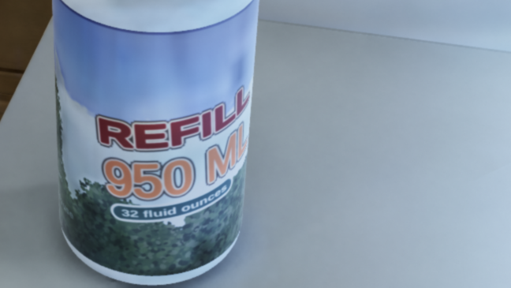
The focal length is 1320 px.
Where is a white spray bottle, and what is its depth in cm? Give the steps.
Location: (174, 68)
Opposite edges: (54, 59), (254, 59)
Apparent span = 254 − 54 = 200 px
Physical span ≈ 8.3 cm
Distance = focal length × physical span / apparent span = 1320 × 8.3 / 200 = 54.8 cm
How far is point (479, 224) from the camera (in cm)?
63.3
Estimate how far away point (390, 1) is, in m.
0.75
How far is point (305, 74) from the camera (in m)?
0.73
